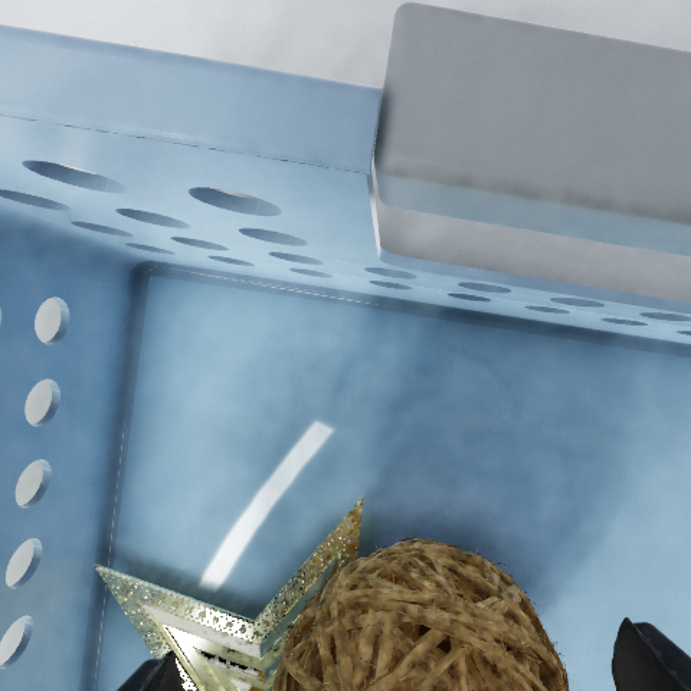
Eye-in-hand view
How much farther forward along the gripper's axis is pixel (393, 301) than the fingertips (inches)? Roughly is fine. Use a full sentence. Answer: The approach-axis offset between the TCP and pixel (393, 301) is 2 in.
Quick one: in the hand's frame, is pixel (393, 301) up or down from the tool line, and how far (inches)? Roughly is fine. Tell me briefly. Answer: The gripper should go 2 in up.
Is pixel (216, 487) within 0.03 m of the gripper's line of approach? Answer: No.
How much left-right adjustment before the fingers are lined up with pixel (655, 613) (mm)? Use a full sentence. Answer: The lateral move that lines the hand up with pixel (655, 613) is 61 mm to the right.
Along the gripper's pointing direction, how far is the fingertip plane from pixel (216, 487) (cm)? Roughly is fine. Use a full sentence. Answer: Pixel (216, 487) lies ahead of the gripper tips, along the gripper axis, by 4 cm.
